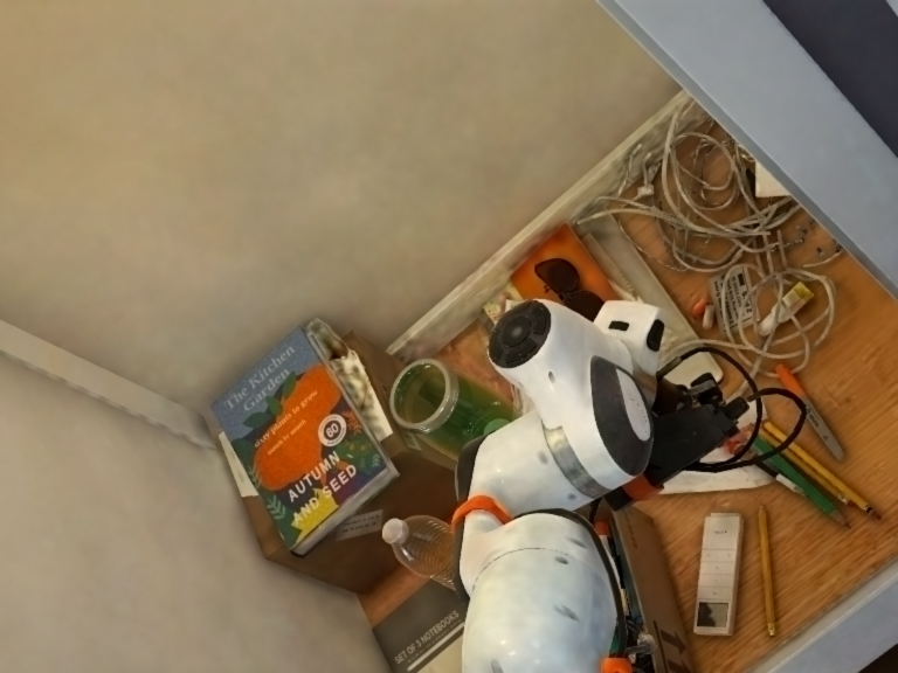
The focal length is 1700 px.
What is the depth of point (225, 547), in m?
1.942
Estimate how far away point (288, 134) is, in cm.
185.7
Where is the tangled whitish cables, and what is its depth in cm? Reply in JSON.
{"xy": [671, 220], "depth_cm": 200.7}
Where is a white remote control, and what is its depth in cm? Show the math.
Location: (717, 569)
Endpoints: (713, 635), (725, 513)
Size in the image = √((725 - 713)² + (635 - 513)²) = 123 px
Actual size ≈ 13.5 cm
Distance = focal length × actual size / size in the image = 1700 × 13.5 / 123 = 186.6 cm
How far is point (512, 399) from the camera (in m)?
2.105
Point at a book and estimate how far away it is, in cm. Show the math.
Location: (333, 445)
Endpoints: (248, 475), (357, 407)
Size in the image = √((357 - 248)² + (475 - 407)²) = 128 px
Actual size ≈ 15.4 cm
Distance = focal length × actual size / size in the image = 1700 × 15.4 / 128 = 204.5 cm
